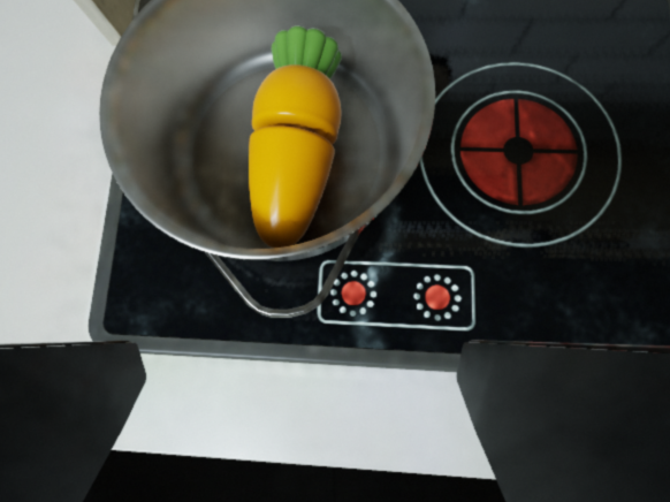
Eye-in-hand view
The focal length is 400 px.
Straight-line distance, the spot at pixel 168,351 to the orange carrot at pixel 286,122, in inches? It's about 4.4 in.
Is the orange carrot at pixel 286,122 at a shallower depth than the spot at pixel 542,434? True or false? False
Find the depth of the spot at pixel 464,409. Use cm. Somewhere near 17.7 cm.
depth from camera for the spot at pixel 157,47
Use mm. The spot at pixel 157,47 sits about 163 mm away.
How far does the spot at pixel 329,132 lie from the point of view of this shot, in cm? It's about 16.6 cm away.
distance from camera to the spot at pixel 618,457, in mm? The depth is 47 mm.
